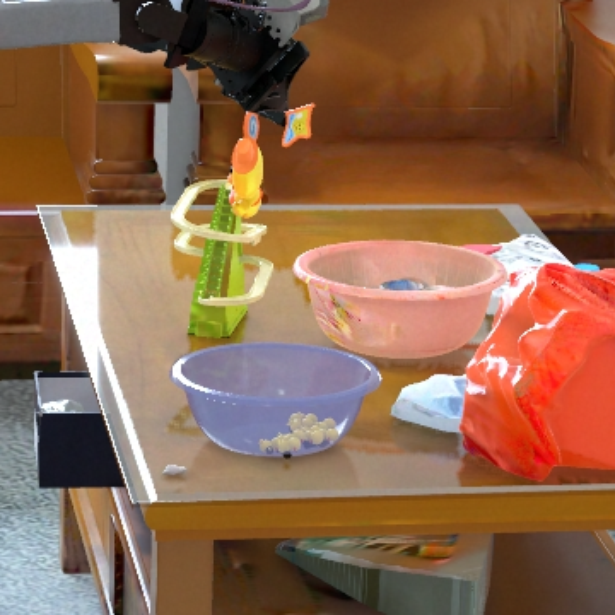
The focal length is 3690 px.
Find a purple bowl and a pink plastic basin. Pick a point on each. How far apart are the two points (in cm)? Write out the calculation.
Purple bowl: at (301, 386), depth ≈ 416.6 cm
Pink plastic basin: at (335, 275), depth ≈ 453.6 cm
Difference across the image ≈ 13.0 cm
Depth difference = 453.6 − 416.6 = 37.0 cm
Straight-line distance = √(difference across the image² + depth difference²) = √(13.0² + 37.0²) = 39.2 cm
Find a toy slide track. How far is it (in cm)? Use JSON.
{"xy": [212, 320], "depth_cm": 447.6}
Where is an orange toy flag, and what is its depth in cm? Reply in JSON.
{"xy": [301, 115], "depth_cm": 435.0}
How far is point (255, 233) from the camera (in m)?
4.593
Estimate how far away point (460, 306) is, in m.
4.389
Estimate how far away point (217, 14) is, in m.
4.117
